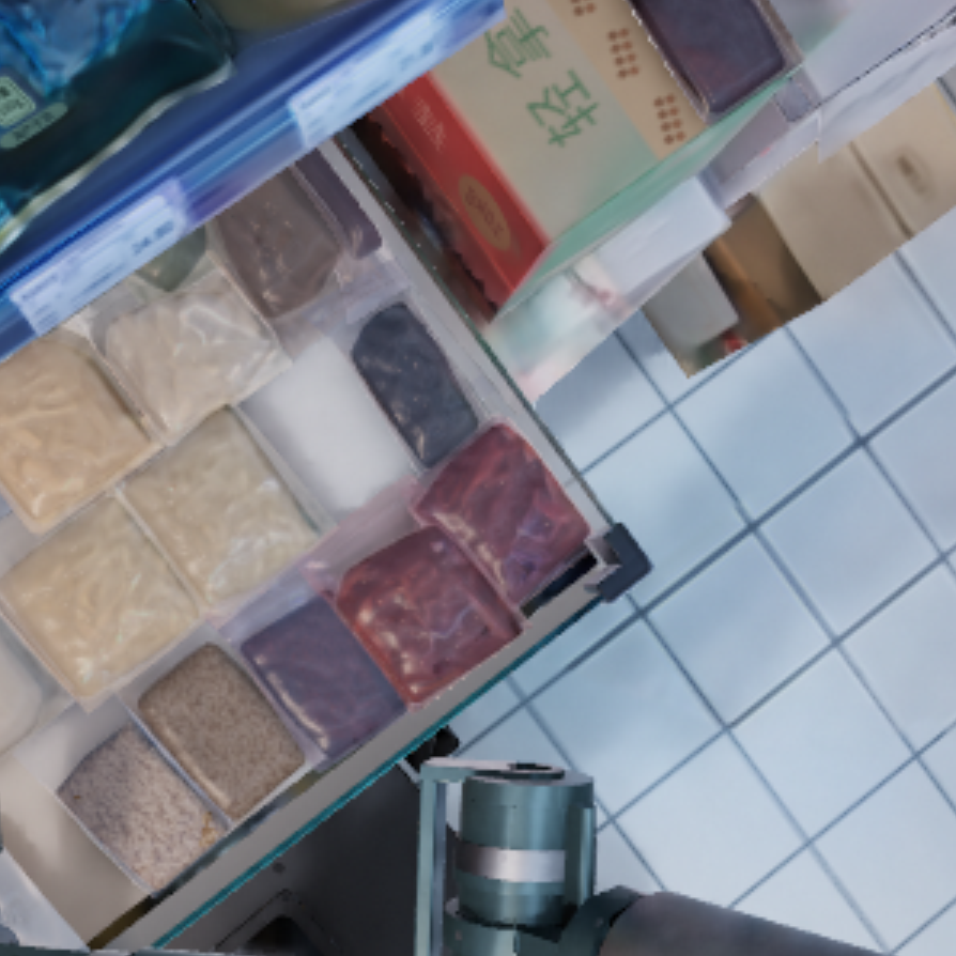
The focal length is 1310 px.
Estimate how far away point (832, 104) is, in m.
1.035
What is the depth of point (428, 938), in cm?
57.6
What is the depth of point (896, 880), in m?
1.900
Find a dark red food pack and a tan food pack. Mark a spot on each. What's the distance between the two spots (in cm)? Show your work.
Dark red food pack: at (425, 588), depth ≈ 95.4 cm
Tan food pack: at (72, 415), depth ≈ 92.9 cm
Difference in the image plane ≈ 27.9 cm
Depth difference = 95.4 - 92.9 = 2.5 cm
Distance = sqrt(difference in the image plane^2 + depth difference^2) = sqrt(27.9^2 + 2.5^2) = 28.0 cm
